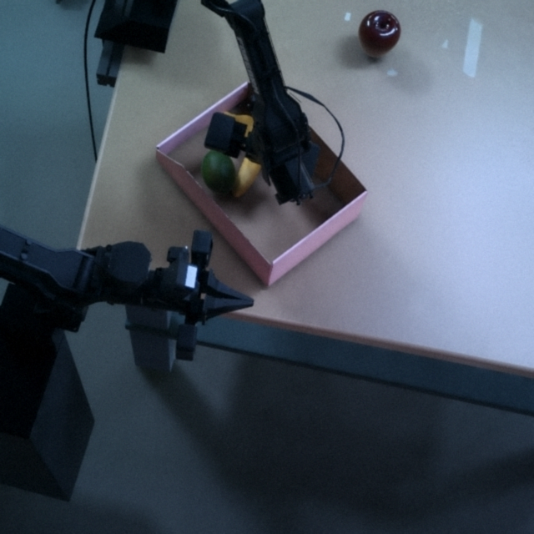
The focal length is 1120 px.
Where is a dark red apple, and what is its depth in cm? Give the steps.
Pixel: (384, 32)
Opposite edges: (362, 49), (395, 16)
Apparent size = √((395 − 362)² + (49 − 16)²) = 47 px
True size ≈ 8.4 cm
Depth = focal length × true size / apparent size = 1120 × 8.4 / 47 = 200.2 cm
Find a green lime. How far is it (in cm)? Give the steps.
Pixel: (219, 171)
Opposite edges: (201, 167), (236, 178)
Apparent size = √((236 − 201)² + (178 − 167)²) = 37 px
True size ≈ 6.3 cm
Depth = focal length × true size / apparent size = 1120 × 6.3 / 37 = 190.7 cm
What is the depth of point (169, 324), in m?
2.461
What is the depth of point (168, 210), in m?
1.937
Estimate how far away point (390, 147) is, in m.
2.007
